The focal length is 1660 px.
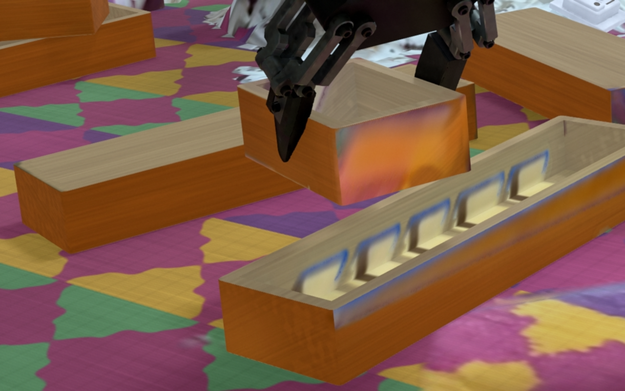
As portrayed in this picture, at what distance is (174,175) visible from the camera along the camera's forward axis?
1.001 metres

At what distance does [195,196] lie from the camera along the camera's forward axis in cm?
101.2

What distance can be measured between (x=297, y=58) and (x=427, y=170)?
8.6 cm

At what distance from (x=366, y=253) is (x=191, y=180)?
0.163 meters

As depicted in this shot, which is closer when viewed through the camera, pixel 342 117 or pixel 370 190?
pixel 370 190

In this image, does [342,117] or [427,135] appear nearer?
[427,135]

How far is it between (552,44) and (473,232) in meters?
0.374

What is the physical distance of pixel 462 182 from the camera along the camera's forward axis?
37.10 inches

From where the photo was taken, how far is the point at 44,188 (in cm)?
98.7

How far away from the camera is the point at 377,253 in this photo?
895mm

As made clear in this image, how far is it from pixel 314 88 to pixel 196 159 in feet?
0.778

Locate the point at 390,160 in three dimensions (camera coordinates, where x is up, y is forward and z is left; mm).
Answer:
(17, 799, -37)

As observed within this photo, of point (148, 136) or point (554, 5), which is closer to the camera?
point (148, 136)

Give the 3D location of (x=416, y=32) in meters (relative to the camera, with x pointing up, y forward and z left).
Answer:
(0.077, 0.785, -0.049)

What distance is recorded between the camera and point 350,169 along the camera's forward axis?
78.9 centimetres

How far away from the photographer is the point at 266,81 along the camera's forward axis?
2.860ft

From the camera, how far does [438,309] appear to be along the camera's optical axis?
826 mm
